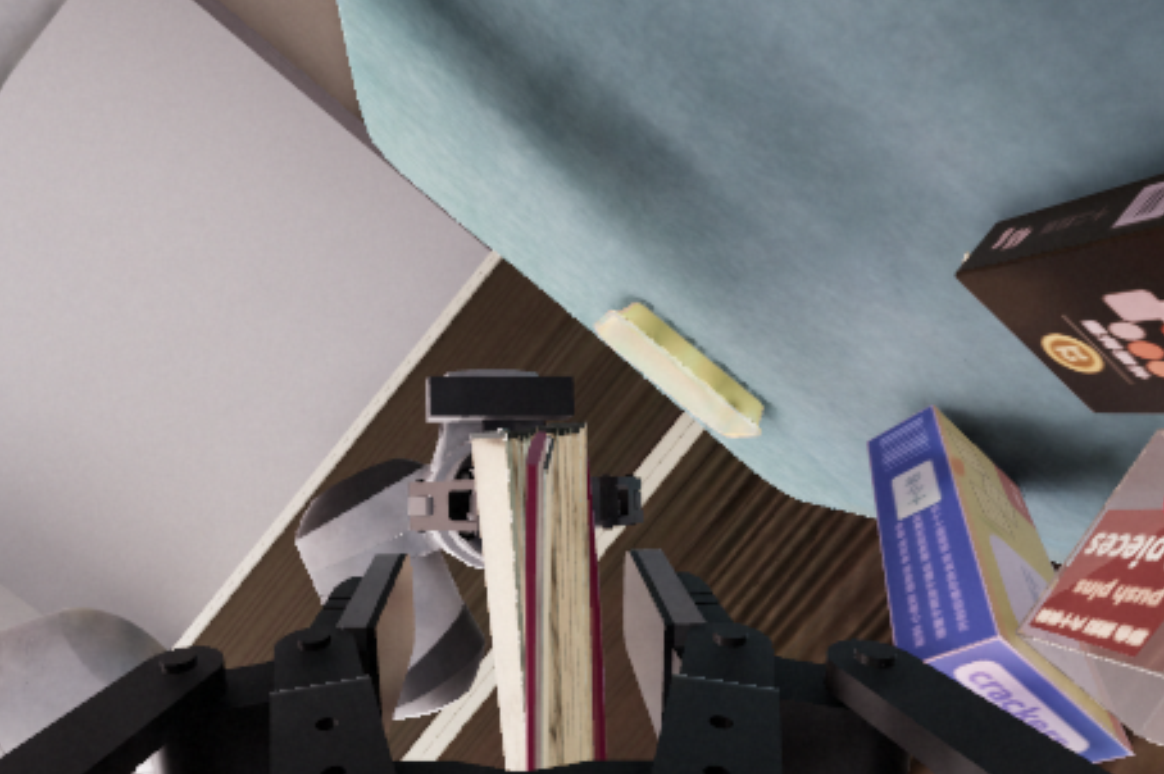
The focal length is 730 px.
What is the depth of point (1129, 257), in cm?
23.6
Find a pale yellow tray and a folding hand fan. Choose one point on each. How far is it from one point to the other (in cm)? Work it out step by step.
Pale yellow tray: pixel (711, 385), depth ≈ 69.6 cm
Folding hand fan: pixel (567, 675), depth ≈ 23.7 cm
Offset across the image ≈ 24.1 cm
Depth offset = 69.6 − 23.7 = 45.9 cm
Total distance = √(offset across the image² + depth offset²) = √(24.1² + 45.9²) = 51.8 cm
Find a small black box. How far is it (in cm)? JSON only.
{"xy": [1065, 278], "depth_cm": 26.2}
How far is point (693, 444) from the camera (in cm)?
121.3
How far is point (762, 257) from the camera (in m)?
0.465
